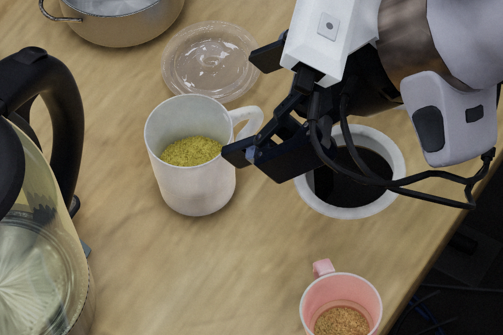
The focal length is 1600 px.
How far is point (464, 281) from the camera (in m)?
2.118
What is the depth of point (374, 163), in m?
2.227
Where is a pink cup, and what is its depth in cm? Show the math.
Pixel: (329, 295)
Edges: (299, 304), (377, 330)
Size in the image = sqrt((377 - 299)**2 + (330 - 304)**2) = 82 px
True size ~ 6.2 cm
Depth = focal length * true size / size in the image = 1600 * 6.2 / 82 = 121.0 cm
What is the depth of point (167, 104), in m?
1.303
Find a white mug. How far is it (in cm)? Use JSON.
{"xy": [177, 123], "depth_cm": 132.9}
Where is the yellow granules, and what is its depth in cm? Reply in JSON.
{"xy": [192, 147], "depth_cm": 134.1}
